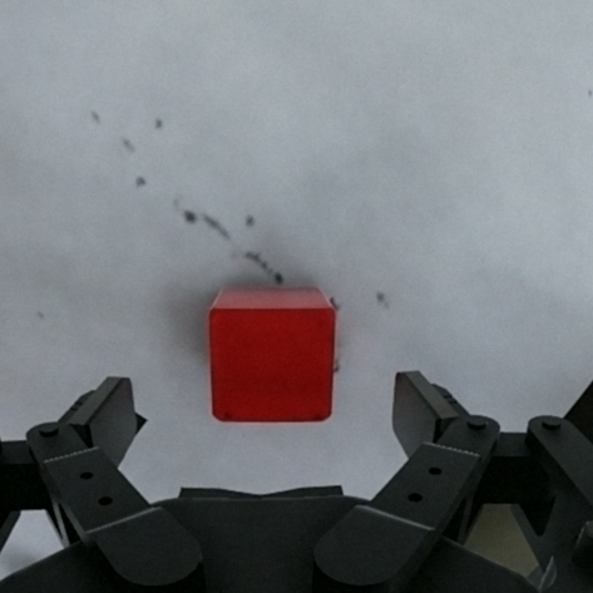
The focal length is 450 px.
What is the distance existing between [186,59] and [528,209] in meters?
0.190

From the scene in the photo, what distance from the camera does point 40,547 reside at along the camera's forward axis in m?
0.239

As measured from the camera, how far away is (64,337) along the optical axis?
0.693 ft

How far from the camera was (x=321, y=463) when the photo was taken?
233 millimetres

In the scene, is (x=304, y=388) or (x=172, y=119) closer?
(x=304, y=388)

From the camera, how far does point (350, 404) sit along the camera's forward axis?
0.744 ft

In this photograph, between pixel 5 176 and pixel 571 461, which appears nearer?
pixel 571 461

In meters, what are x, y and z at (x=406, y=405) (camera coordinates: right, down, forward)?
(0.033, 0.033, 0.130)

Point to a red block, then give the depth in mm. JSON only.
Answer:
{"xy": [268, 329], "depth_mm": 167}

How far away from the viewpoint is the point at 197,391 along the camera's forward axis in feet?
0.724

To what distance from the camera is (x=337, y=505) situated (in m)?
0.075

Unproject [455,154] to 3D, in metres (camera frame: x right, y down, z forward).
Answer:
(0.080, -0.068, 0.205)

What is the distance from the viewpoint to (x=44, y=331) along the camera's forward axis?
0.688ft

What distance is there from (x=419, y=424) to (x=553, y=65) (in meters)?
0.210

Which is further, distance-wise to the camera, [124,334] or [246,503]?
[124,334]

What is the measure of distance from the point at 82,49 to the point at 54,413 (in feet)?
0.643

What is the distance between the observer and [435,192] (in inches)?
8.19

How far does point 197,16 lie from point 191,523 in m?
0.210
